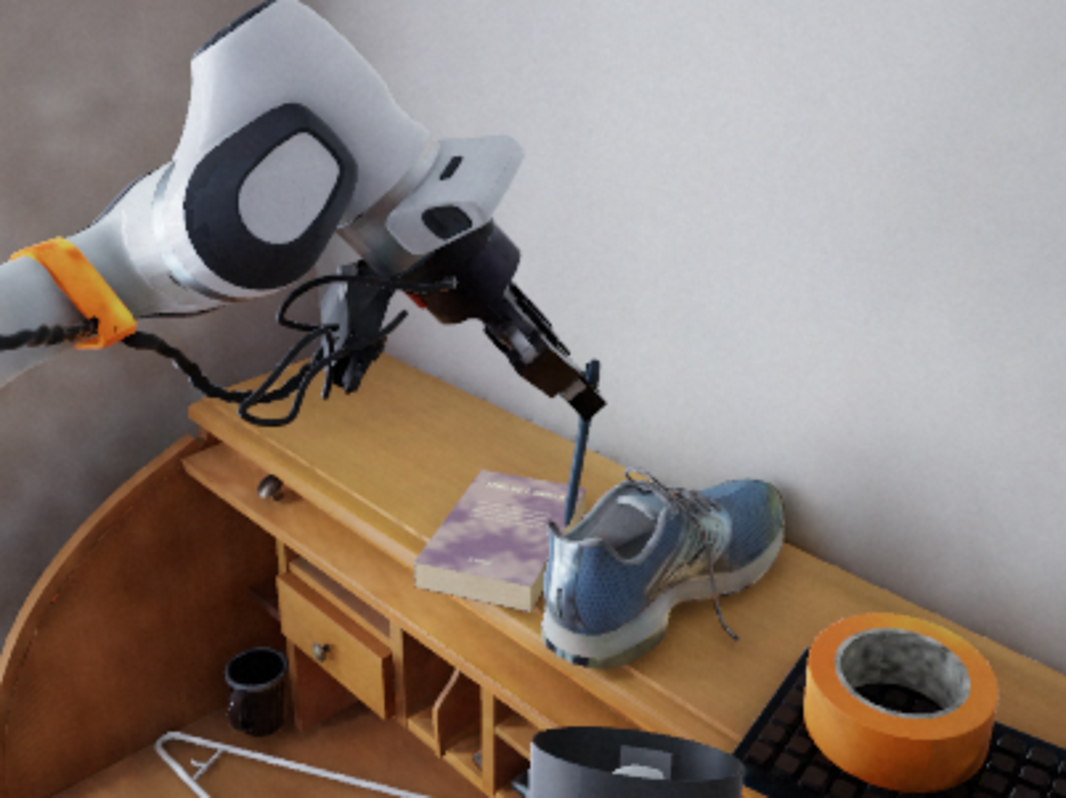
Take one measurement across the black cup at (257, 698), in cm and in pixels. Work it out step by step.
True size ≈ 10.9 cm
Edge pixels: (257, 647), (257, 737)
Apparent size = 737 − 647 = 90 px
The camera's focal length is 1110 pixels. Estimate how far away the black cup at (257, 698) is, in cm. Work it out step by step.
Distance from the camera = focal length × true size / apparent size = 1110 × 10.9 / 90 = 134.4 cm
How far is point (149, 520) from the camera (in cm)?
128.7
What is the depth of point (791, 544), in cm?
101.1
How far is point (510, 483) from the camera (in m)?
1.058
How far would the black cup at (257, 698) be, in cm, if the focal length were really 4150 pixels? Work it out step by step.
Distance from the camera = focal length × true size / apparent size = 4150 × 10.9 / 90 = 502.6 cm
